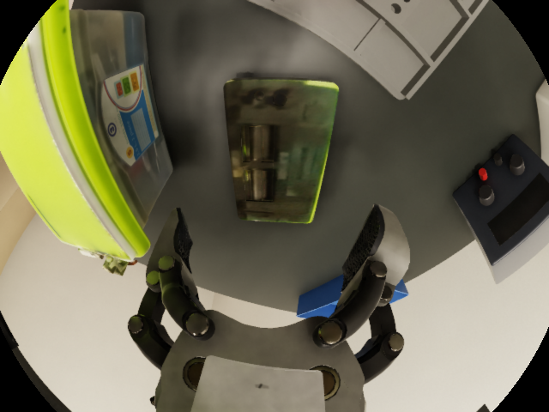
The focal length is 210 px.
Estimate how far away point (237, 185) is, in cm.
18.4
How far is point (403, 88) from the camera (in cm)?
11.9
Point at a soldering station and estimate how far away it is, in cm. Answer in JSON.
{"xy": [492, 209], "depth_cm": 13.0}
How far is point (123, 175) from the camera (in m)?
0.11
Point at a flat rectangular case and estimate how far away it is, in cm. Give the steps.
Position in the image: (266, 154)
Edges: (229, 150), (328, 150)
Size in pixels = 328 - 229 = 99 px
Physical size ~ 7.8 cm
Distance = focal length * physical size / size in pixels = 210 * 7.8 / 99 = 16.5 cm
